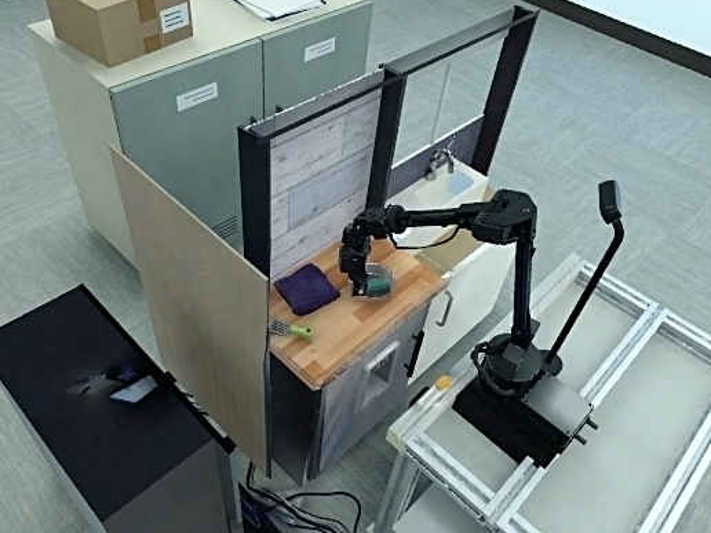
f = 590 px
I need to know if the purple folded towel located at <306, 294> is closer than 2 m to the camera. Answer in JSON.
Answer: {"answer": true}
Taking 0.5 m as the threshold, is the point at <608, 196> beyond it from the camera? Answer in JSON.
Answer: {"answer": true}
Tell me the distance between the camera and the point at <670, 335>. Measure in meters. Roughly is fine. Answer in JSON.
Answer: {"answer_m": 1.3}
